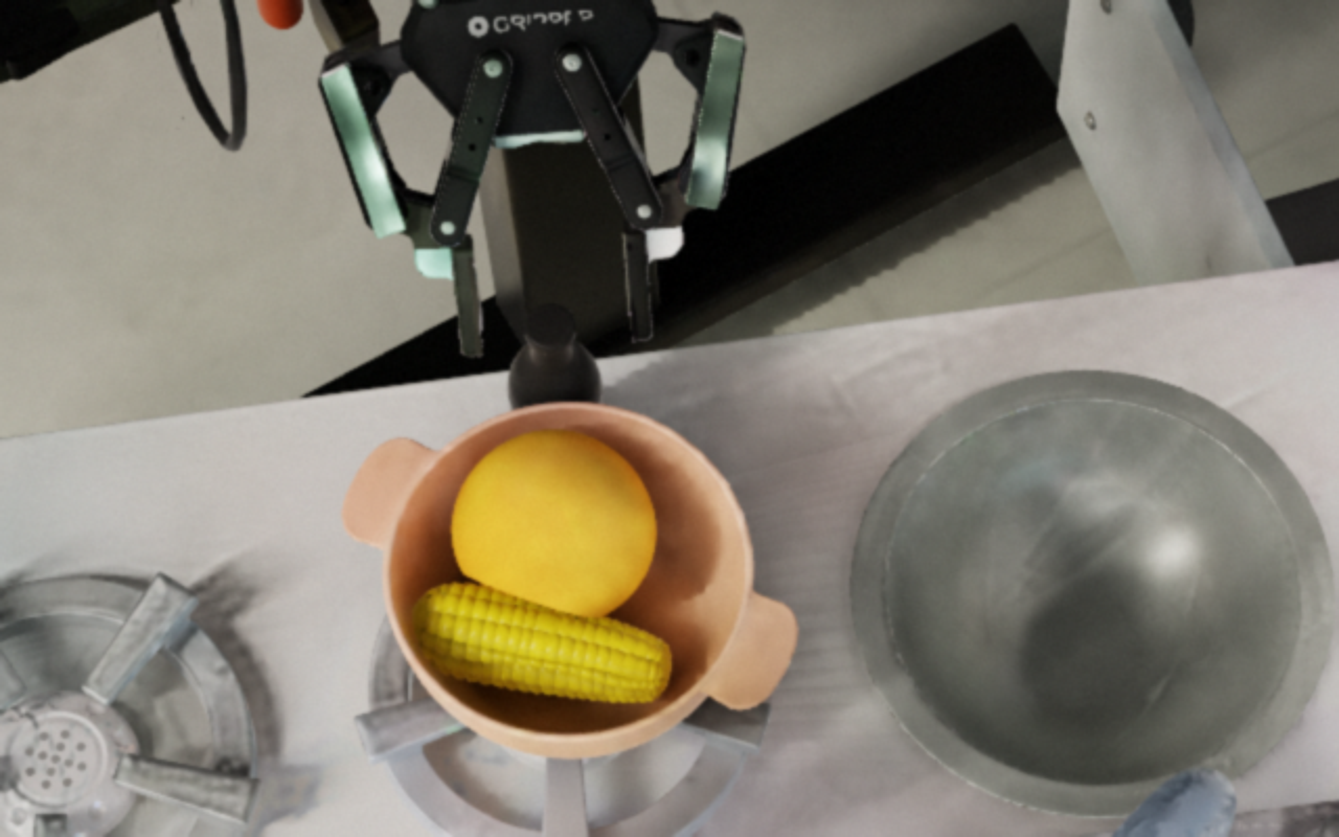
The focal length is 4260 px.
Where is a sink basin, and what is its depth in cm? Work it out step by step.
Pixel: (1042, 666)
Edges: (866, 666), (1315, 516)
Size in pixels = √((1315 - 866)² + (666 - 516)²) = 473 px
True size ≈ 16.5 cm
Depth = focal length × true size / size in pixels = 4260 × 16.5 / 473 = 148.6 cm
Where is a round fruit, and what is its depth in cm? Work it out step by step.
Pixel: (534, 528)
Edges: (462, 486), (654, 550)
Size in pixels = √((654 - 462)² + (550 - 486)²) = 202 px
True size ≈ 6.6 cm
Depth = focal length × true size / size in pixels = 4260 × 6.6 / 202 = 139.2 cm
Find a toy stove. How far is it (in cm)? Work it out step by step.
Pixel: (59, 748)
Edges: (131, 588), (131, 807)
Size in pixels = 807 - 588 = 219 px
True size ≈ 7.6 cm
Depth = focal length × true size / size in pixels = 4260 × 7.6 / 219 = 147.8 cm
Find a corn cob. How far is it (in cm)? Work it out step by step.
Pixel: (553, 653)
Edges: (412, 615), (667, 684)
Size in pixels = √((667 - 412)² + (684 - 615)²) = 264 px
True size ≈ 8.6 cm
Depth = focal length × true size / size in pixels = 4260 × 8.6 / 264 = 138.8 cm
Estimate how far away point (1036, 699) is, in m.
1.499
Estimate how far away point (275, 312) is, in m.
2.496
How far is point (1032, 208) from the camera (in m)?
2.512
